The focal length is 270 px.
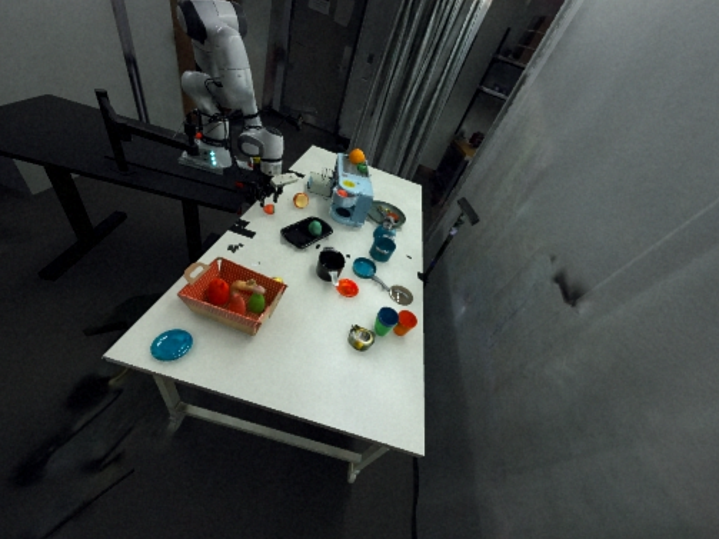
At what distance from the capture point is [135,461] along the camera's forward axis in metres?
1.16

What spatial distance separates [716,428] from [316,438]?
4.537 ft

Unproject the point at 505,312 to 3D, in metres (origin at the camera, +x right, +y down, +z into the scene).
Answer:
(0.584, 0.169, 1.108)

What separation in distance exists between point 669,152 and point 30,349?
2534mm

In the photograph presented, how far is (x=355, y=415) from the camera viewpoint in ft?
2.64

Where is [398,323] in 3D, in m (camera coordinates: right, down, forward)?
(0.138, 0.196, 1.007)

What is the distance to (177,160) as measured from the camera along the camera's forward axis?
1.36 metres

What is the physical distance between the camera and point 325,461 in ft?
4.46

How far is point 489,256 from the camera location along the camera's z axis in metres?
1.36

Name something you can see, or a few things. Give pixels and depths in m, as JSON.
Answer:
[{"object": "black ridged tray", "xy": [299, 238], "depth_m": 1.267}, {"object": "light blue toaster oven", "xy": [362, 196], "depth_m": 1.326}, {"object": "blue plate", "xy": [173, 342], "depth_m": 0.786}, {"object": "black container", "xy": [330, 266], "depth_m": 1.195}]

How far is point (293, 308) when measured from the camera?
0.99m

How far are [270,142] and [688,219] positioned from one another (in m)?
1.25

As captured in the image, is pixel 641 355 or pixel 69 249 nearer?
pixel 641 355

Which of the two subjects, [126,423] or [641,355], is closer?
[641,355]

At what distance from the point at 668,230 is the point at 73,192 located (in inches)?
100.36

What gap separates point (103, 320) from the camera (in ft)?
4.67

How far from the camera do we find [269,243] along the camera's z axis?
1.19m
